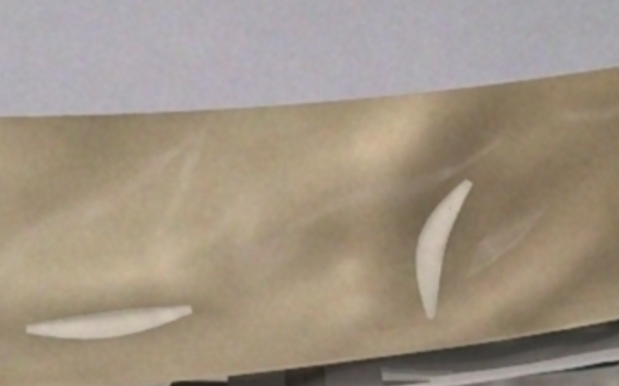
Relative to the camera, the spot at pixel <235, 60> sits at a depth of 10.7 cm.
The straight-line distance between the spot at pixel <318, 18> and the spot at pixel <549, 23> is 1.6 cm.
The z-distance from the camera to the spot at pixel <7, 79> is 10.7 cm.
